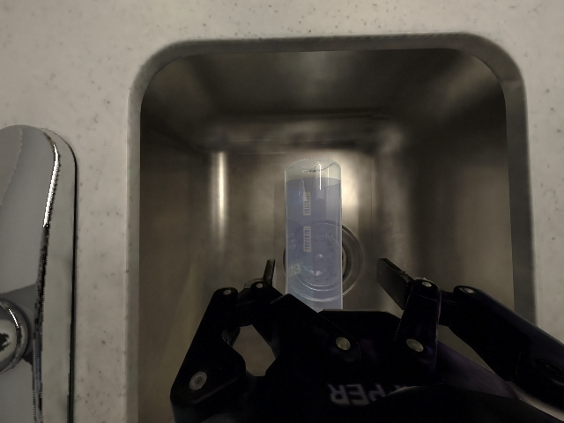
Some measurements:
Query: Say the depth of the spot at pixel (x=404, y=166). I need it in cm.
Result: 24.5 cm
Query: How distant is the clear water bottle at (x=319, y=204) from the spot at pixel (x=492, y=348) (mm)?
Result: 146 mm
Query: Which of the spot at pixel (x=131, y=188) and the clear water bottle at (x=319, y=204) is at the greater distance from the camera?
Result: the clear water bottle at (x=319, y=204)
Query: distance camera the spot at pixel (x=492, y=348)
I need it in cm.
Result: 8.3 cm
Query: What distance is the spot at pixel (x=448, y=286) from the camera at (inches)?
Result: 7.3 in
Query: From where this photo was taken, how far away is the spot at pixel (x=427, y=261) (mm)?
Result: 212 mm
